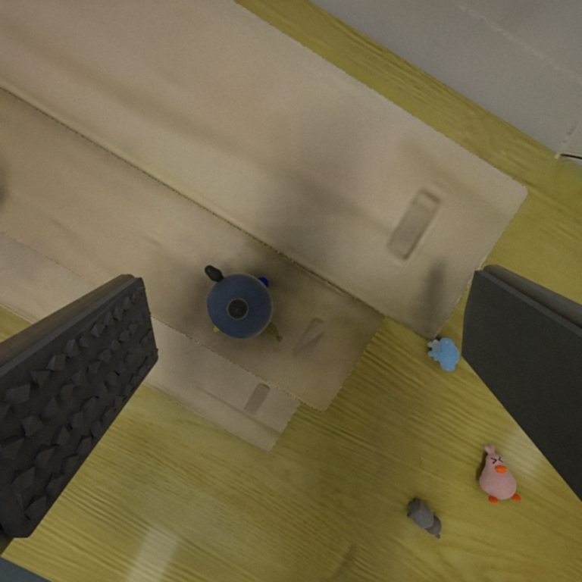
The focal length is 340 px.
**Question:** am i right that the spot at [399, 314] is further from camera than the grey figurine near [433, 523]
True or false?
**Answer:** False

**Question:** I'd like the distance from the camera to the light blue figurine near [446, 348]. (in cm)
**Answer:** About 26.3 cm from the camera.

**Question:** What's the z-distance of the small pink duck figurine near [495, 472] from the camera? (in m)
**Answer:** That's 0.281 m.

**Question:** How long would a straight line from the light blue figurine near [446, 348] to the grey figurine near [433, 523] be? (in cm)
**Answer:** Somewhere around 15.8 cm.

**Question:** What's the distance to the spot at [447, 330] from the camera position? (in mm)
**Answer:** 287 mm, roughly.

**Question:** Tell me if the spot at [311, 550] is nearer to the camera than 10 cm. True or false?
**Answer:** False

